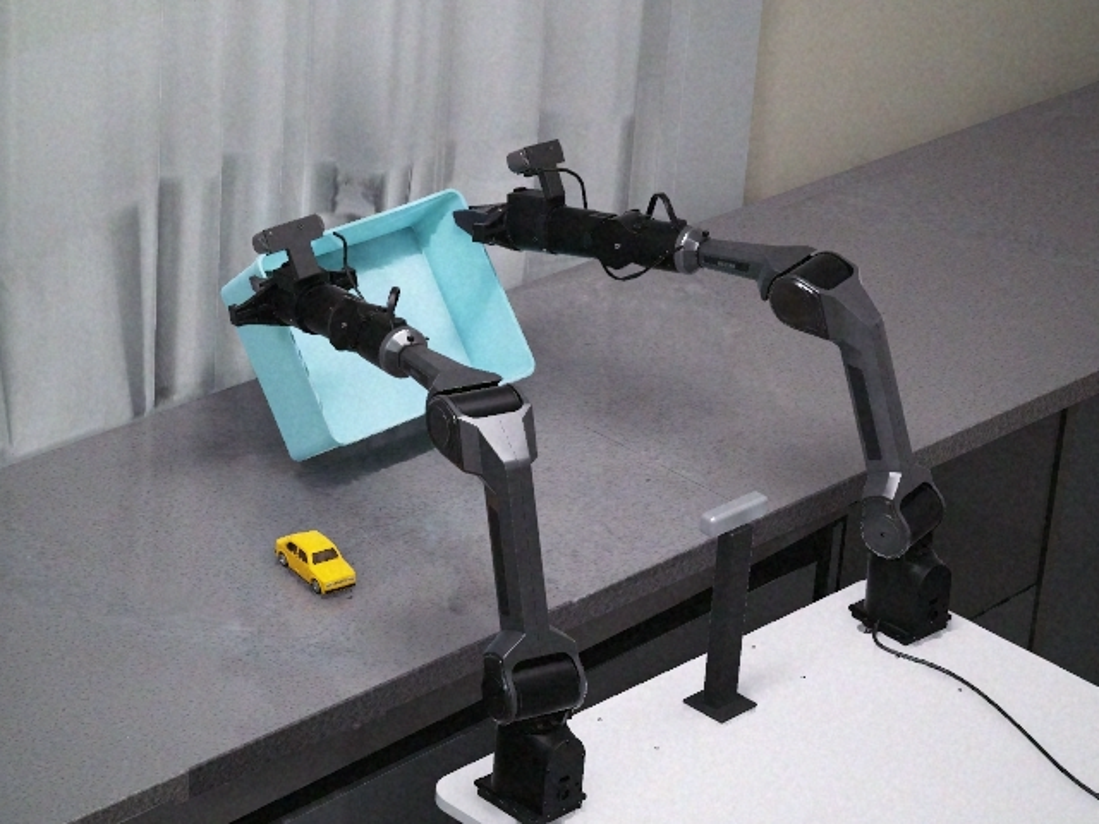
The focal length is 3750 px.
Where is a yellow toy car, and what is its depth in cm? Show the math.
Position in the image: (296, 555)
Endpoints: (286, 537), (350, 588)
Apparent span = √((350 − 286)² + (588 − 537)²) = 82 px
True span ≈ 9.5 cm
Depth = focal length × true span ÷ apparent span = 3750 × 9.5 ÷ 82 = 434.5 cm
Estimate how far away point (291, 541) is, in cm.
413.5
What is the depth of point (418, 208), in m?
4.47
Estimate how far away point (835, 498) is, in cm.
442.9
